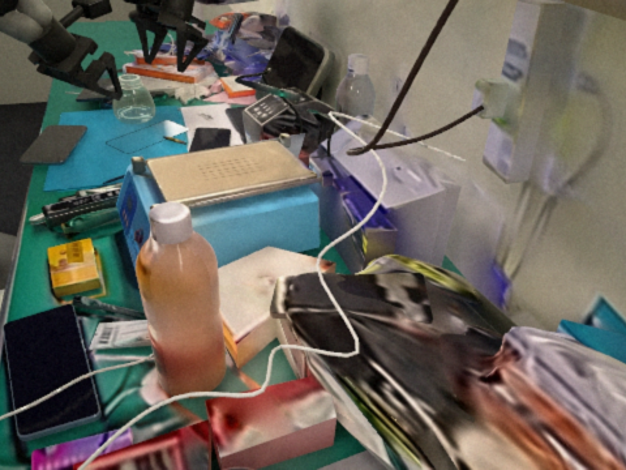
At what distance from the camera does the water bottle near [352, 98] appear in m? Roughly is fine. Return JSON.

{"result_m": 0.74}

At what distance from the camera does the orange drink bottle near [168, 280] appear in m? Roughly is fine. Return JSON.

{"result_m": 0.41}

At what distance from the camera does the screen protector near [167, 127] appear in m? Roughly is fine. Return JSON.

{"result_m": 1.01}

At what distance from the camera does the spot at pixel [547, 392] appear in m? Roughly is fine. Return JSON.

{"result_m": 0.39}

